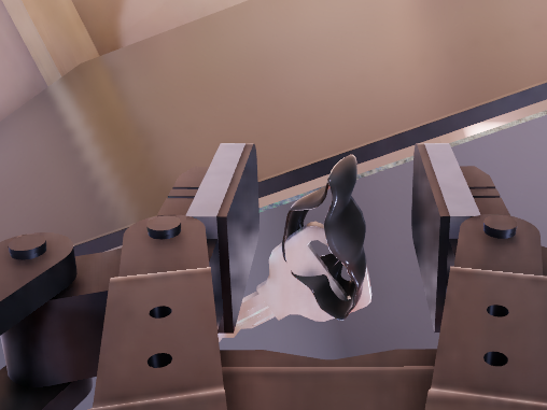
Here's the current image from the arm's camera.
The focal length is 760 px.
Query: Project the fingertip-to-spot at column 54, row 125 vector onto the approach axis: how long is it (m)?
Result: 0.30 m
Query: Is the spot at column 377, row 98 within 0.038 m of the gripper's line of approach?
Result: Yep
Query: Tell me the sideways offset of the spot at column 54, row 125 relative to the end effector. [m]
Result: 0.17 m left
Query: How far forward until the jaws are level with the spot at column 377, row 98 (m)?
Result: 0.12 m
